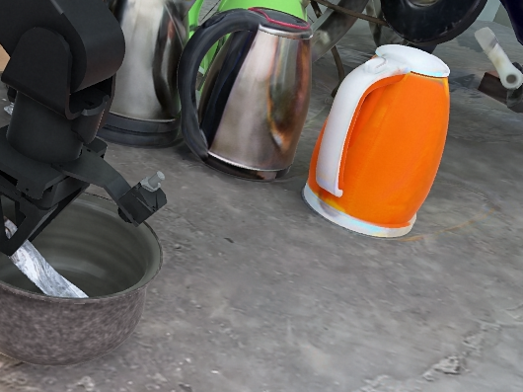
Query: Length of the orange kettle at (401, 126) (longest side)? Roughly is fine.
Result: 24 cm
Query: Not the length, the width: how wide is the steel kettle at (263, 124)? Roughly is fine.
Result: 18 cm
